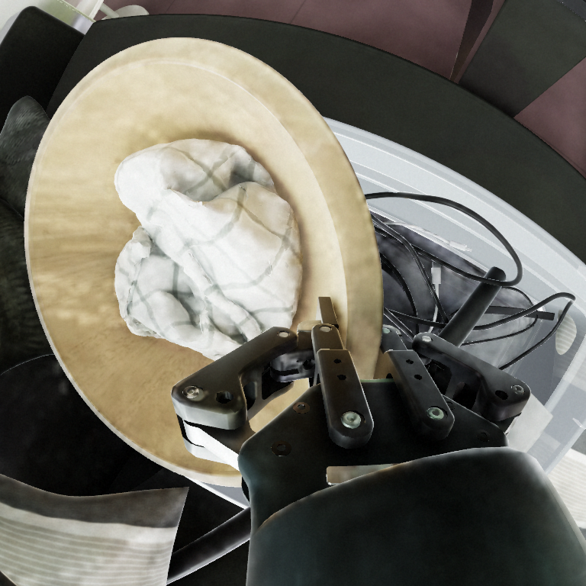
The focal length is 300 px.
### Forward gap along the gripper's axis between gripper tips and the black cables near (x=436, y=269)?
14.3 cm from the fingertips.

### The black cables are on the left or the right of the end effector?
Confirmed: right.

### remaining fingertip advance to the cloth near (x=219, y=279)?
Something like 4.0 cm.

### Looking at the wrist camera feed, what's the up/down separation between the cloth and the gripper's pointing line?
That's 0.6 cm up, gripper frame.

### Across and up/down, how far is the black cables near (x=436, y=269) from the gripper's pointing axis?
Shift 13.7 cm right and 1.6 cm down.

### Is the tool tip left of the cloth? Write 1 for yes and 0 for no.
0

